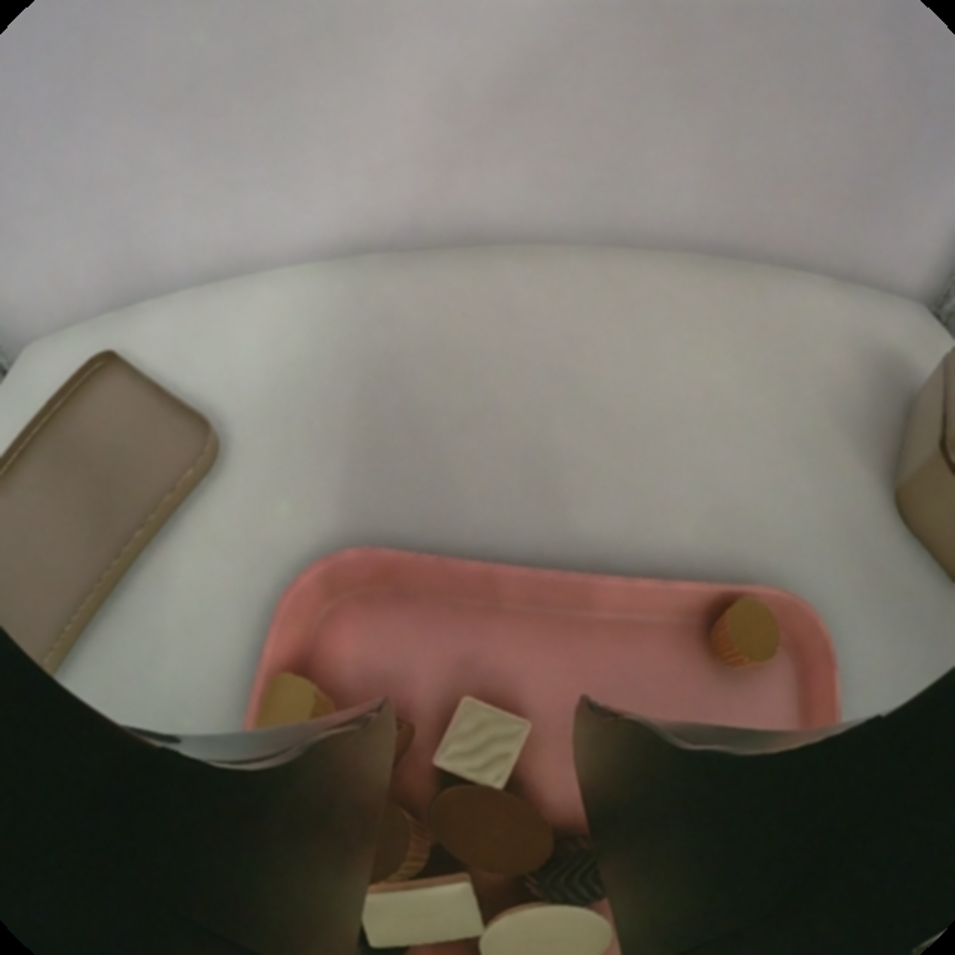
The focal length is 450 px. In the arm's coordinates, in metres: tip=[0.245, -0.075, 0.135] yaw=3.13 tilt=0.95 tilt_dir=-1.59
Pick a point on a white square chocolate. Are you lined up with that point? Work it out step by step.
White square chocolate: at (470, 755)
Going straight down, the gripper lands at: (486, 705)
Gap right in the picture ≈ -0.005 m
Gap up in the picture ≈ -0.017 m
Picture right, in the arm's axes = (cos(yaw), sin(yaw)) = (cos(3.13), sin(3.13)) = (-1.000, 0.012)
Picture up, in the arm's axes = (-sin(yaw), cos(yaw)) = (-0.012, -1.000)
Move = gap right × picture right + gap up × picture up = -0.005 × (-1.000, 0.012) + (-0.017) × (-0.012, -1.000) = (0.005, 0.017) m
New position = tip + move = (0.245, -0.075) + (0.005, 0.017) = (0.250, -0.058) m
Distance to move = √(0.005² + 0.017²) = 0.018 m
Lined up (within 0.02 m)? 0.018 < 0.02, so yes
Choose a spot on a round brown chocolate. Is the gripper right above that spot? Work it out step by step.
Round brown chocolate: at (751, 617)
Going straight down, the gripper lands at: (486, 705)
Gap right in the picture ≈ 0.099 m
Gap up in the picture ≈ 0.021 m
Picture right, in the arm's axes = (cos(yaw), sin(yaw)) = (cos(3.13), sin(3.13)) = (-1.000, 0.012)
Picture up, in the arm's axes = (-sin(yaw), cos(yaw)) = (-0.012, -1.000)
Move = gap right × picture right + gap up × picture up = 0.099 × (-1.000, 0.012) + 0.021 × (-0.012, -1.000) = (-0.099, -0.020) m
New position = tip + move = (0.245, -0.075) + (-0.099, -0.020) = (0.146, -0.095) m
Distance to move = √((-0.099)² + (-0.020)²) = 0.101 m
Lined up (within 0.02 m)? 0.101 ≥ 0.02, so no
